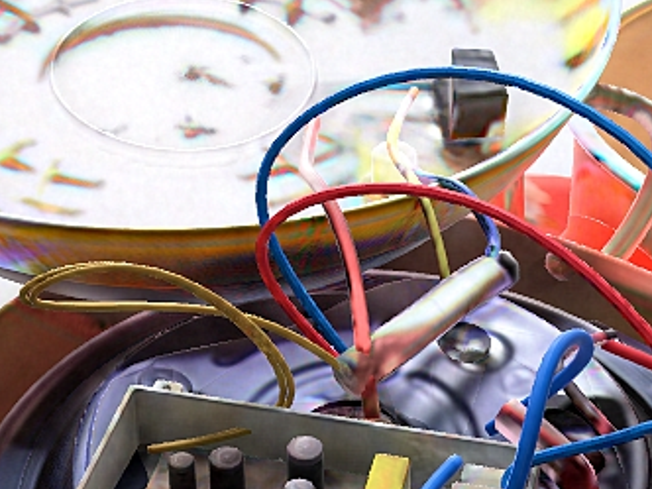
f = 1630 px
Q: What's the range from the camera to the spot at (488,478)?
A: Roughly 35.9 cm from the viewpoint.
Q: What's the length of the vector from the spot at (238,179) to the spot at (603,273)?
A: Around 11.5 cm.
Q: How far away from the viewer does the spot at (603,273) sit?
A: It's 48.8 cm away.
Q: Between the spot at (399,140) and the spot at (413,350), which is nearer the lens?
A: It looks like the spot at (413,350) is nearer.
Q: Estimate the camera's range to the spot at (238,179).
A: 50.4 cm or so.
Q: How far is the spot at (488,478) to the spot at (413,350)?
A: About 4.5 cm.
